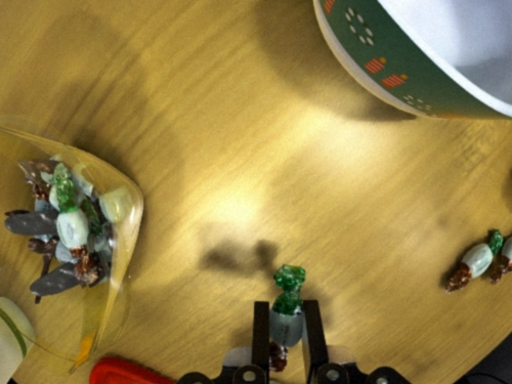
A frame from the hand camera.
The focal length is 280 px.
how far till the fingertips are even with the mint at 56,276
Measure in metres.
0.008
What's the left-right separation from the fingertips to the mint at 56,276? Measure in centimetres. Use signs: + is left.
14.1
